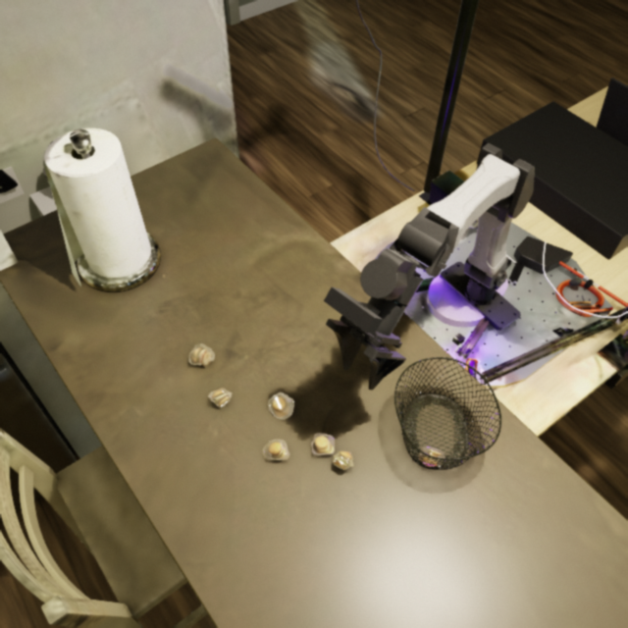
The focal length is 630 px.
**Tell me how far into the scene the black basket at (416, 401) sits, measured from the camera. Roughly is fine.**
Roughly 4 ft.

**Where along the depth axis is the orange cord at (560, 287), counting from the camera? Roughly is fine.**
Depth: 5 ft.

**Given 2 ft, is the silver paper towel holder at (154, 258) nearer the camera than that? Return a boolean.**
False

**Compute the depth of the white paper towel roll at (104, 208) in camera coordinates. Roughly is fine.**
Roughly 4 ft from the viewpoint.

**Let me check the distance from the orange cord at (560, 287) to the silver paper towel holder at (154, 258). Roughly is fine.**
My estimate is 3 ft.

**distance from camera to the spot at (554, 517)? Roughly is fine.**
Estimated at 3 ft.

**distance from camera to the spot at (463, 397)? Roughly is fine.**
Roughly 4 ft.

**Quick check: how far is the white paper towel roll at (104, 208) from the black basket at (416, 401)? Roughly is fine.**
Just about 2 ft.

